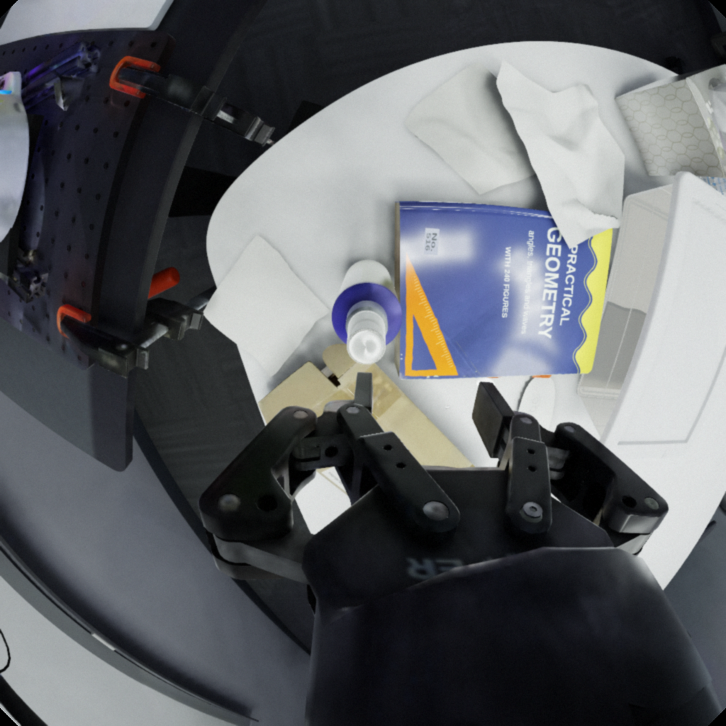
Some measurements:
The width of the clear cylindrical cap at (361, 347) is 2.1cm.
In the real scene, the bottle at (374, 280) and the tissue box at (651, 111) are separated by 38.8cm, point to point.
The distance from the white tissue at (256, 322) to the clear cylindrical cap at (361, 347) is 23.4cm.
